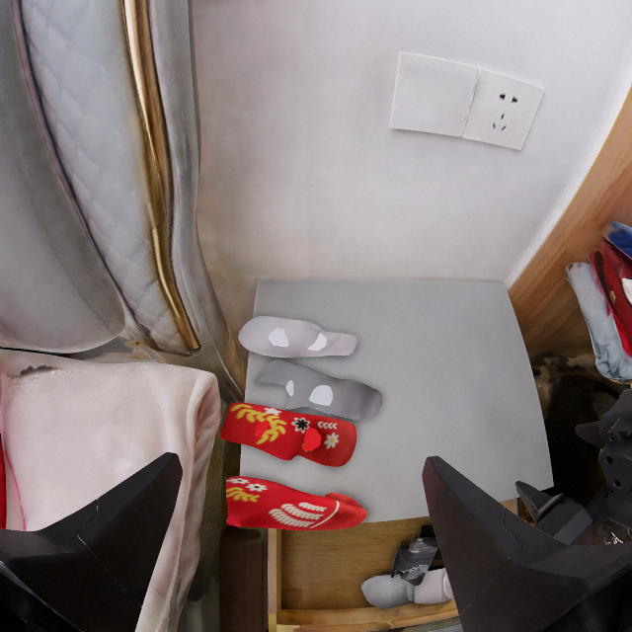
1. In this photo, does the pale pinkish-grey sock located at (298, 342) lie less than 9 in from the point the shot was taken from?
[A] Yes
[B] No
B
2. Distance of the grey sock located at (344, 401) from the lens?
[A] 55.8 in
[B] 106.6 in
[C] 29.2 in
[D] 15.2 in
D
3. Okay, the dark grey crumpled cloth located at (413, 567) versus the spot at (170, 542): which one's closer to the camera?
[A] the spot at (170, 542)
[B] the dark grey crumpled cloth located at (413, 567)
A
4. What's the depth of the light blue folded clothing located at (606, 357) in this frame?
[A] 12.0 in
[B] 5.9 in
A
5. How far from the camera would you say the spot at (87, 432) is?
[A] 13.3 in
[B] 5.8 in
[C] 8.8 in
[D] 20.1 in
C
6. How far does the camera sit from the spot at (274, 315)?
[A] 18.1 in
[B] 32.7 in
A
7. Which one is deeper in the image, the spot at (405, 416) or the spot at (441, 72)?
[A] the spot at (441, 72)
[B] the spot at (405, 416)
B
